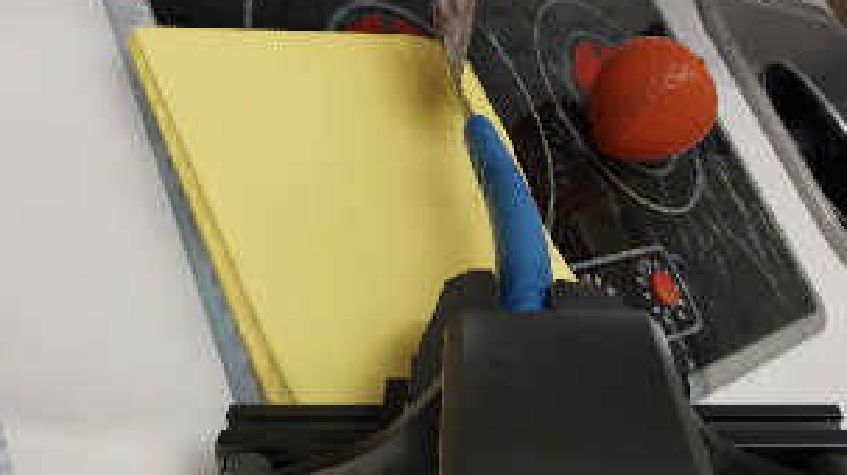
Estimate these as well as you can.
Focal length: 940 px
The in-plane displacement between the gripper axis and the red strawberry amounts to 46 millimetres right and 12 millimetres up.
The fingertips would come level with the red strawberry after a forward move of 113 millimetres.
